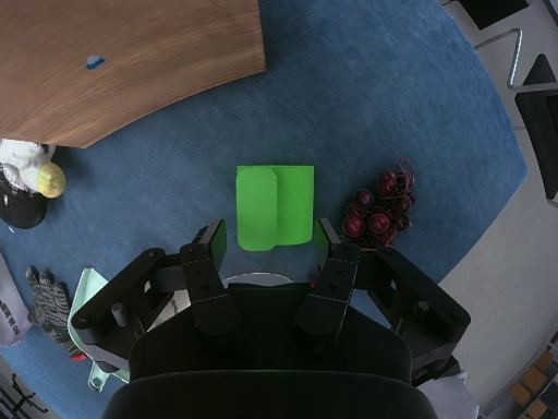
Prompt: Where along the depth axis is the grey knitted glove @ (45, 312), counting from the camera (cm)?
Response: 22.0 cm.

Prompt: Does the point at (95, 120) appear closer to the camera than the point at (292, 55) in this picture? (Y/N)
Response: Y.

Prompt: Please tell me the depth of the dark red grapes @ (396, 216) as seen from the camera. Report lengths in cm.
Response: 20.7 cm.

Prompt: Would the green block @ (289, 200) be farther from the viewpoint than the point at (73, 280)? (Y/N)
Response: N.

